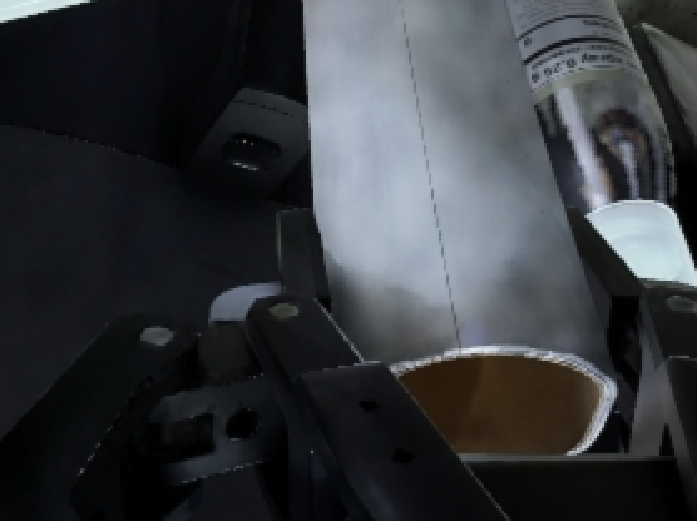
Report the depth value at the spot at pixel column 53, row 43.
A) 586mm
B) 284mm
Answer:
B) 284mm
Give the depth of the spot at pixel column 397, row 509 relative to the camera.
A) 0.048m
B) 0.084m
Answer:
B) 0.084m
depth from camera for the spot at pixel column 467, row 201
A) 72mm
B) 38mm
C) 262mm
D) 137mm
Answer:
D) 137mm
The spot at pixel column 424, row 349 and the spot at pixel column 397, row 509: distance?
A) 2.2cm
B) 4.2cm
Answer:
B) 4.2cm
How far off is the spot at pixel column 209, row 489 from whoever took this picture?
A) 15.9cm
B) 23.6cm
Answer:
B) 23.6cm
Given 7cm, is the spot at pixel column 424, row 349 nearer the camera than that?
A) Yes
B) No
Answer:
B) No
